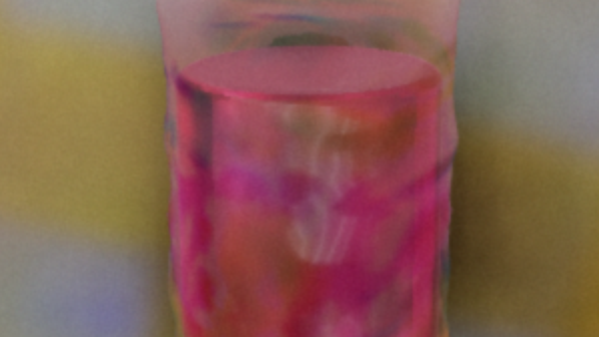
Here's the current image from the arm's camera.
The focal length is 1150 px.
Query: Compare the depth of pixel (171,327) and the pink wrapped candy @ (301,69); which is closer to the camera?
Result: I'd say the pink wrapped candy @ (301,69).
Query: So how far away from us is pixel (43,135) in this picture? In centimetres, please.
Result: I'd estimate 15.2 cm.
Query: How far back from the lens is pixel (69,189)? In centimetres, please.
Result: Roughly 15.4 cm from the viewpoint.
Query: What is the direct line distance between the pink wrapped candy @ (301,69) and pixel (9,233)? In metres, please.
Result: It's about 0.057 m.
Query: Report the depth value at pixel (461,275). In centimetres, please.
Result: 15.9 cm or so.
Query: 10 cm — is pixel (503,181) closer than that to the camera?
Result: no
